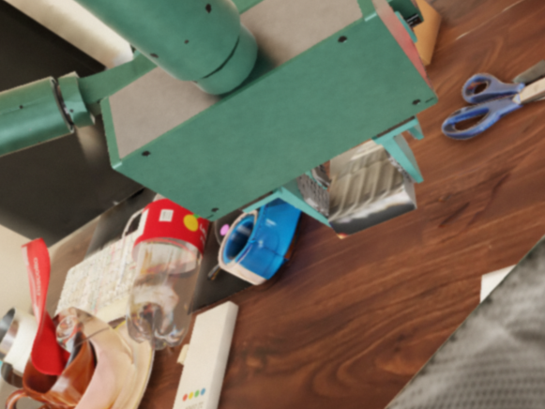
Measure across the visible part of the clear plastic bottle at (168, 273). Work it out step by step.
Physical span ≈ 9.0 cm
Opposite edges: (137, 268), (196, 279)
Span in the image = √((196 - 137)² + (279 - 268)²) = 60 px
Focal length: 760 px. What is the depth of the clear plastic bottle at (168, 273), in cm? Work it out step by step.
Distance = focal length × physical span / span in the image = 760 × 9.0 / 60 = 114.0 cm
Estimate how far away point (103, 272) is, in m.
1.441
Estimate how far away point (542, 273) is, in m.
0.241
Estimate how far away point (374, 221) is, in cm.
48.8
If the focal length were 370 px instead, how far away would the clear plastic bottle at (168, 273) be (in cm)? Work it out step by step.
Distance = focal length × physical span / span in the image = 370 × 9.0 / 60 = 55.5 cm
